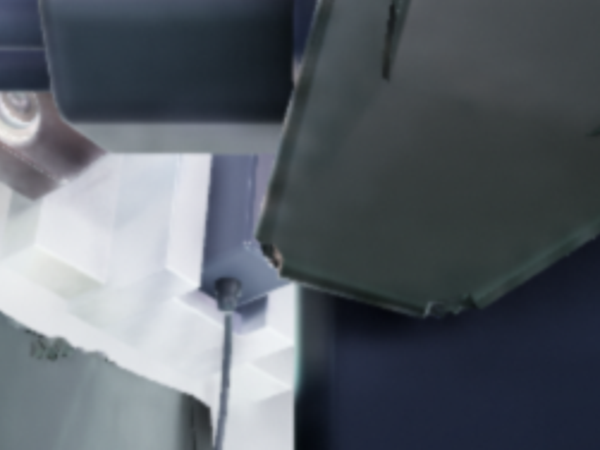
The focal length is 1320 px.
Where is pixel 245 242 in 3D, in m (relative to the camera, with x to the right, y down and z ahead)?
(-0.016, 0.005, 0.388)

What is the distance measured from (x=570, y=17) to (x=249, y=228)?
1.056ft

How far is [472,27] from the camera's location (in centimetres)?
7.0

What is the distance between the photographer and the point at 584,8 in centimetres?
7.0

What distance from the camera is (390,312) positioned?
0.245ft

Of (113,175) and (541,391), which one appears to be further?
(113,175)

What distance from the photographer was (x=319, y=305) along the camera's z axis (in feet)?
0.247

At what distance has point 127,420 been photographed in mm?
63

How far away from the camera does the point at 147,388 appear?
68 mm

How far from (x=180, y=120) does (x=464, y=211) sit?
0.023m

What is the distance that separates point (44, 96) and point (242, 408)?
0.434 feet

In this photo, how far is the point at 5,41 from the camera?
8.5 centimetres

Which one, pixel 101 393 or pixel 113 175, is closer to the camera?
pixel 101 393

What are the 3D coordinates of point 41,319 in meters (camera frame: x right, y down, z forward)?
(-0.077, 0.028, 0.394)

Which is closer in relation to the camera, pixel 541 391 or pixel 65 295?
pixel 541 391

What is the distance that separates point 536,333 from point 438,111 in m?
0.014

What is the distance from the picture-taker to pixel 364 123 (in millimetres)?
70

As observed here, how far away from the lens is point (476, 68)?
0.230ft

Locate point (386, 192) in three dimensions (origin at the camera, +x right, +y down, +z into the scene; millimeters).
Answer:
(5, -2, 71)
